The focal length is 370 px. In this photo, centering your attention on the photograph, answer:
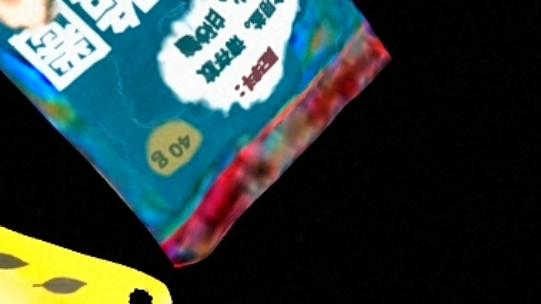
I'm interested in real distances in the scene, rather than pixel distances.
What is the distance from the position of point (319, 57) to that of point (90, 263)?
4.33 inches

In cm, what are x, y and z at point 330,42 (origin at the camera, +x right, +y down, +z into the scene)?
(2.1, -4.1, 14.5)

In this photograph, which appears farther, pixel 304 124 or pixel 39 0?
pixel 304 124

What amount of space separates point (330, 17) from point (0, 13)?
0.370ft

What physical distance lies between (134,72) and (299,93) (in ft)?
0.205

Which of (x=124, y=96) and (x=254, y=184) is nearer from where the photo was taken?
(x=124, y=96)

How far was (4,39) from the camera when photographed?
9.4 centimetres

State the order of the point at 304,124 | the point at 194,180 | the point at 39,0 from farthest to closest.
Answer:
1. the point at 304,124
2. the point at 194,180
3. the point at 39,0

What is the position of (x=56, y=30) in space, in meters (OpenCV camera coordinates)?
(-0.062, -0.036, 0.096)

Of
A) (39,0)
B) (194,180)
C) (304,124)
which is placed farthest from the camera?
(304,124)

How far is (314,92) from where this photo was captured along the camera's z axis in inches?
5.97

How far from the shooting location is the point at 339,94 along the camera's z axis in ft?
0.515

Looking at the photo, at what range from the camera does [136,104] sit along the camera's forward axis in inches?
4.09

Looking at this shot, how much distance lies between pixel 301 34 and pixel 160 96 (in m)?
0.055

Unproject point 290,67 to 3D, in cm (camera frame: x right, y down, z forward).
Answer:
(0.6, -2.9, 13.2)

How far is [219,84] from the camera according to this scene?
115mm

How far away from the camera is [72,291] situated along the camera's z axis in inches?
4.59

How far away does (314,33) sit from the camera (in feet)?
0.451

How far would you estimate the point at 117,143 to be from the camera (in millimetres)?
104

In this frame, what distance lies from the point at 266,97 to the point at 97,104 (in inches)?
2.23

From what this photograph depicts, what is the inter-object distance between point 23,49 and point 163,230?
73 millimetres

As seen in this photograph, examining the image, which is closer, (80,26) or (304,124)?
(80,26)

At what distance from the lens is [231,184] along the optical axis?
0.436ft
